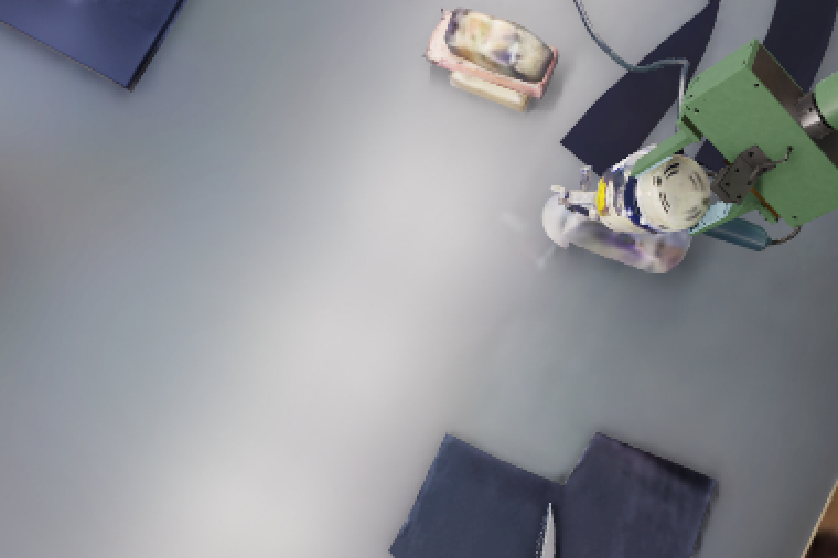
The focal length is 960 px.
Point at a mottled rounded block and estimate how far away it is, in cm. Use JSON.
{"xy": [470, 29], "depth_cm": 105.8}
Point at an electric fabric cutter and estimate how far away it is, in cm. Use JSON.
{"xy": [664, 201], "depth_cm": 87.1}
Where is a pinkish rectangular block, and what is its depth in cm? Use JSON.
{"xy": [439, 54], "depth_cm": 110.0}
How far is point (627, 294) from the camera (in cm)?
110.7
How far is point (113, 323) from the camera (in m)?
1.110
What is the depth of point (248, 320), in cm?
110.8
